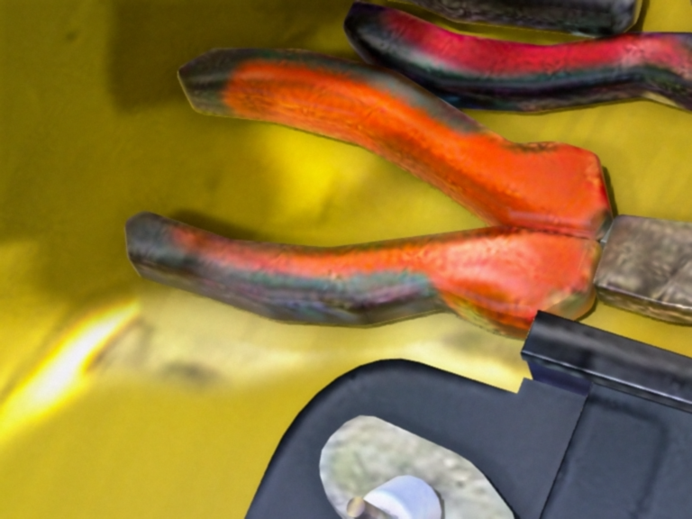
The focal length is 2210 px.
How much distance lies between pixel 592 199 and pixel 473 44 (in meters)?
0.050

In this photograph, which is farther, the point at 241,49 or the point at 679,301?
the point at 241,49

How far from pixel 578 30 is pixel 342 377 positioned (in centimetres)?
16.0

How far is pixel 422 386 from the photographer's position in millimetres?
364

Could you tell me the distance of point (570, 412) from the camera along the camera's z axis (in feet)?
1.173

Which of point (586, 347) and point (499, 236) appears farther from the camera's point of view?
point (499, 236)

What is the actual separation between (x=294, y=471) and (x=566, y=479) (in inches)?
1.82

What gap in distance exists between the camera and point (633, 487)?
13.42 inches

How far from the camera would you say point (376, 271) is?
480mm

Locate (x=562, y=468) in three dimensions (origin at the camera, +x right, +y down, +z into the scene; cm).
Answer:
(3.4, 3.3, 34.5)

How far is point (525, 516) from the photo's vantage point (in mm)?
351

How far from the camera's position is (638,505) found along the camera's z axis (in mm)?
340

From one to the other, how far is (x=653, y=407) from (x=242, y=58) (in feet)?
0.633

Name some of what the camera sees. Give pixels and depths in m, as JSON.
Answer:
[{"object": "orange handled pliers", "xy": [530, 186], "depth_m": 0.482}]

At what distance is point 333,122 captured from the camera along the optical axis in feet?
1.647

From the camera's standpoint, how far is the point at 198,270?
48.9cm

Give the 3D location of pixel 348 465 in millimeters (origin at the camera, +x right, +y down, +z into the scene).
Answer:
(0, 33, 355)

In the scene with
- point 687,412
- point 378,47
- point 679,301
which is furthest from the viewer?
point 378,47
